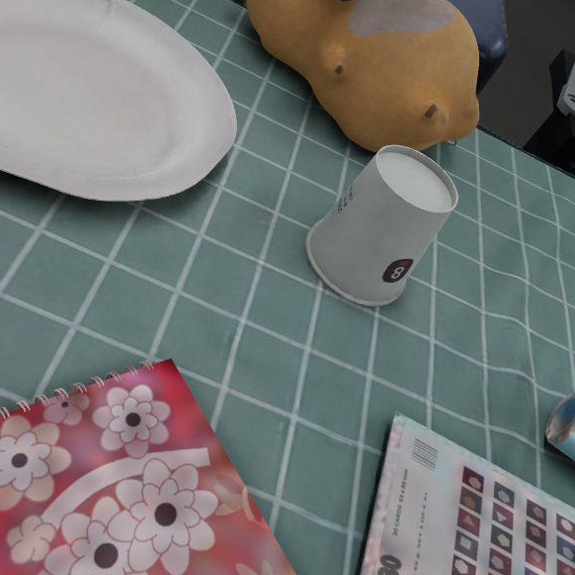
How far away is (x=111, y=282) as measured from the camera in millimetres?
377

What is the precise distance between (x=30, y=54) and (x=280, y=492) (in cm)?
31.2

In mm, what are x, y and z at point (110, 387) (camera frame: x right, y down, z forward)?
(-78, 44, 324)

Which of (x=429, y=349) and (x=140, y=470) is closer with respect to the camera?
(x=140, y=470)

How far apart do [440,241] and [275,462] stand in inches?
9.45

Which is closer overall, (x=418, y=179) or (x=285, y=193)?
(x=418, y=179)

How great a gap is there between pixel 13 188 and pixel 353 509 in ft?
0.791

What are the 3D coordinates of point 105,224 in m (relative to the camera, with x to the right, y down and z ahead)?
(-0.100, -0.034, 0.400)

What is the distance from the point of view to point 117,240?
39.7cm

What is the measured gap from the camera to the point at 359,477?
366 mm

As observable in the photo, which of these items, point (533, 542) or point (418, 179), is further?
point (418, 179)

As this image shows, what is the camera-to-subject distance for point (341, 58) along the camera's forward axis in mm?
506

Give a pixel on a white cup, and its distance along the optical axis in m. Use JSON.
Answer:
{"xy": [390, 195], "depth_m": 0.402}

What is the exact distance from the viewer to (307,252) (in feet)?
1.484

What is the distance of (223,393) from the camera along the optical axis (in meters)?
0.363

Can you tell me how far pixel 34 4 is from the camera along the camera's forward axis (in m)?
0.475

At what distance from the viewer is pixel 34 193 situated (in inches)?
15.47

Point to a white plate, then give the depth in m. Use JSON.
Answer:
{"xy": [117, 110], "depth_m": 0.461}

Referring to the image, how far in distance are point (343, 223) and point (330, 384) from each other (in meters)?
0.096
